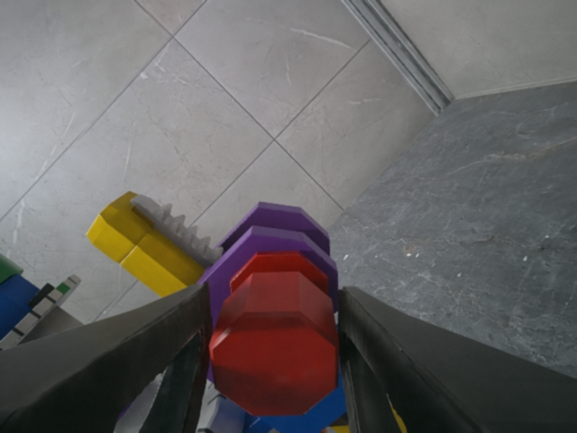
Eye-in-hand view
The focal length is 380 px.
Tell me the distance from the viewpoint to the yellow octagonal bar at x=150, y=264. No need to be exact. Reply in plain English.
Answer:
It's roughly 13 centimetres from the lens.
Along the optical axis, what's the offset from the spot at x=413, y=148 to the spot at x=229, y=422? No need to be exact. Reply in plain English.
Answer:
Something like -49 centimetres.
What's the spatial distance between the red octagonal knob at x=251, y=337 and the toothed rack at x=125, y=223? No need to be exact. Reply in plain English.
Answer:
Looks like 6 centimetres.
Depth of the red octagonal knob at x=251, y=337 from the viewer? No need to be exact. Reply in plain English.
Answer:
9 centimetres from the camera.
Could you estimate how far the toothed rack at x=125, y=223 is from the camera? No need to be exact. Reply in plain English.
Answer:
13 centimetres, roughly.
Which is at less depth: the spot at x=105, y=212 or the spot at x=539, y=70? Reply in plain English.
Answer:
I'd say the spot at x=105, y=212.
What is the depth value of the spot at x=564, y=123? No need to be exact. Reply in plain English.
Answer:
Looks like 39 centimetres.
